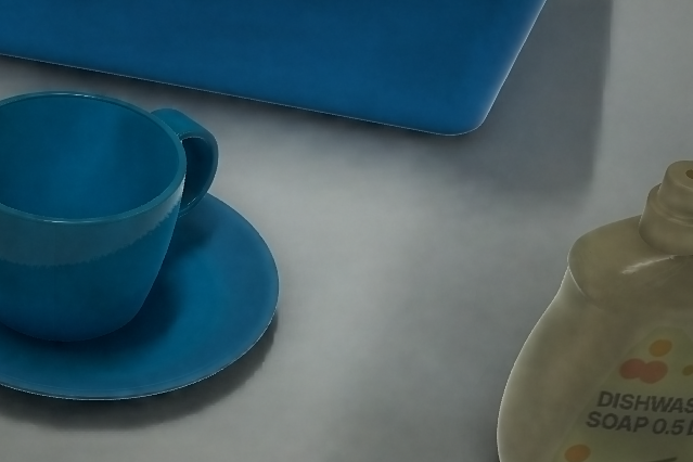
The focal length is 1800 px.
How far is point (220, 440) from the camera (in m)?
0.436
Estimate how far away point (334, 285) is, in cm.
49.0
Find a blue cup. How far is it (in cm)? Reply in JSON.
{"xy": [84, 193], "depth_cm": 47.9}
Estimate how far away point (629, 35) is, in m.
0.621
